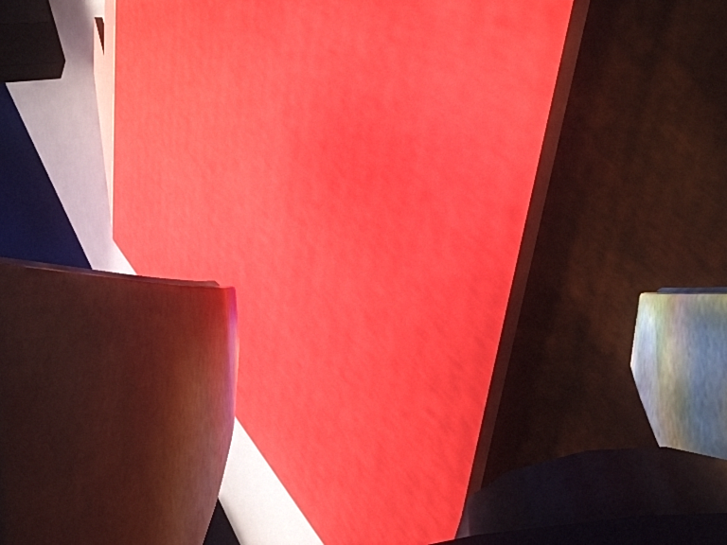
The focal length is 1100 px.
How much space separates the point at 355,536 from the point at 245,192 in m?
0.069

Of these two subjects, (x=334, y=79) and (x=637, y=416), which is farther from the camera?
(x=637, y=416)

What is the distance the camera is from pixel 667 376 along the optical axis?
11.2cm

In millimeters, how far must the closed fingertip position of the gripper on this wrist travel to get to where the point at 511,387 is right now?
136

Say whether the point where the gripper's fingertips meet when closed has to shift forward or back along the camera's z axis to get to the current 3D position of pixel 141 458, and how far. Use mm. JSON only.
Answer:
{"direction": "back", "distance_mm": 42}

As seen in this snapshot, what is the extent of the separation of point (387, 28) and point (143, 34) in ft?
0.359

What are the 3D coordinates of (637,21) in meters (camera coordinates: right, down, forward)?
(0.051, -0.047, 0.205)

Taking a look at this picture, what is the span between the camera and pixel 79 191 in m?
0.578

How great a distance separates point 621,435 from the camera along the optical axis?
226 millimetres

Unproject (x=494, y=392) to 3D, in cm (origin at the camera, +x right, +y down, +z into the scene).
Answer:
(1.8, 1.7, 15.2)

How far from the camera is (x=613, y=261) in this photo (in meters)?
0.220

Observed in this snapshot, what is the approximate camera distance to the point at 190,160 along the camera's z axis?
9.39 inches

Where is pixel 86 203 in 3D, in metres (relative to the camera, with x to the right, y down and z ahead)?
(-0.143, -0.035, 0.569)

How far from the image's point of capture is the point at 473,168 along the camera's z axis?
14.7cm

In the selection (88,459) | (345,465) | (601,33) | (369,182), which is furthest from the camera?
(601,33)

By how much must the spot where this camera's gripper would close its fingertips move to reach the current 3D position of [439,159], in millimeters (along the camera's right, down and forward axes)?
(2, -22, 28)

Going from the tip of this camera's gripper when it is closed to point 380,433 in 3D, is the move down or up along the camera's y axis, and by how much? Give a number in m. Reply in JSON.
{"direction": "down", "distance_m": 0.020}

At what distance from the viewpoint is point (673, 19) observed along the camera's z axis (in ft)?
0.648

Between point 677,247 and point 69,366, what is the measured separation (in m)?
0.157

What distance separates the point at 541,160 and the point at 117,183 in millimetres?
175

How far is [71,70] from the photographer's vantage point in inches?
21.96

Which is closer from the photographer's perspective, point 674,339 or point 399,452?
point 674,339

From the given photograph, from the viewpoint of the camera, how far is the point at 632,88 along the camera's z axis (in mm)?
209

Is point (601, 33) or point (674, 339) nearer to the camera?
point (674, 339)

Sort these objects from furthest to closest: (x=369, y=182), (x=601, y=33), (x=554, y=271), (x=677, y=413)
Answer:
(x=554, y=271)
(x=601, y=33)
(x=369, y=182)
(x=677, y=413)

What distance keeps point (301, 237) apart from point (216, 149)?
0.040m

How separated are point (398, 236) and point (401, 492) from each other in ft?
0.139
